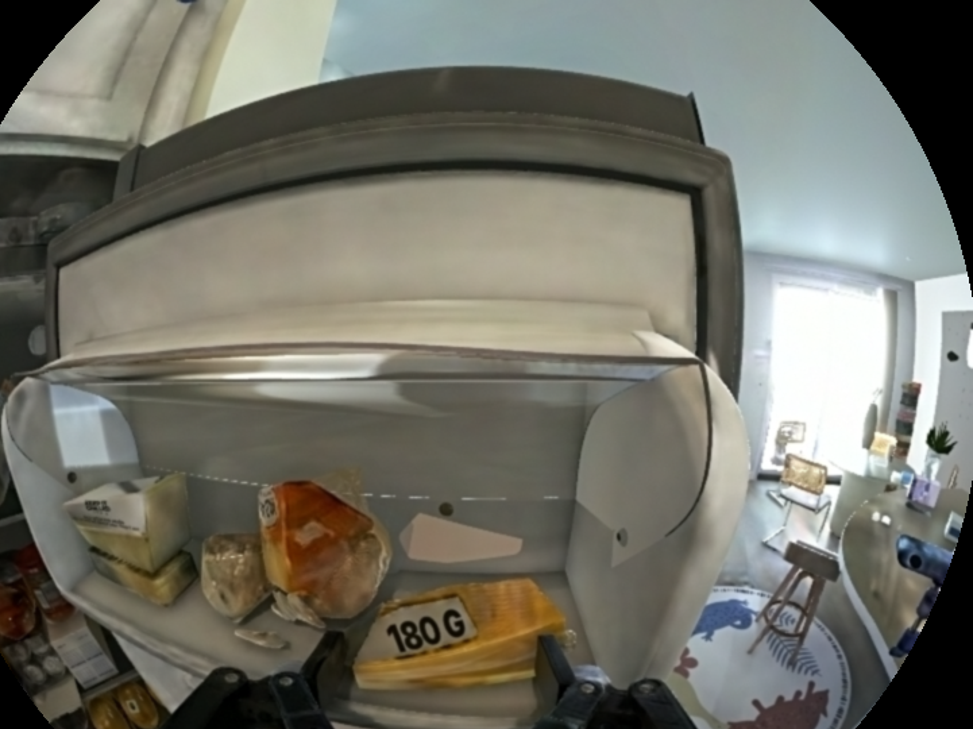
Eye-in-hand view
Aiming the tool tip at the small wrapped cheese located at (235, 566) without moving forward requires 114 mm to the left and 19 mm up.
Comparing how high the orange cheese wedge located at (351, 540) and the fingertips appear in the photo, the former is higher.
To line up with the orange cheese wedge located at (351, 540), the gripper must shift left.
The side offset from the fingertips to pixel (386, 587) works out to 35 mm to the left.
